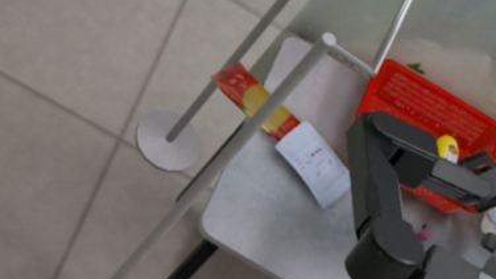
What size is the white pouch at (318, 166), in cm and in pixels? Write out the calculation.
Real size ≈ 18.1 cm
Edges: (290, 131), (340, 195)
Size in the image = √((340 − 290)² + (195 − 131)²) = 81 px
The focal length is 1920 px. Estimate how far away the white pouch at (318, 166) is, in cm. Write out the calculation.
Depth = focal length × real size / size in the image = 1920 × 18.1 / 81 = 429.0 cm
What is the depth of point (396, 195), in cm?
379.9
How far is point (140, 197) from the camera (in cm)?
492.7
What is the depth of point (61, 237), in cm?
476.9
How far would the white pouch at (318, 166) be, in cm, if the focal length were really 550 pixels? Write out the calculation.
Depth = focal length × real size / size in the image = 550 × 18.1 / 81 = 122.9 cm
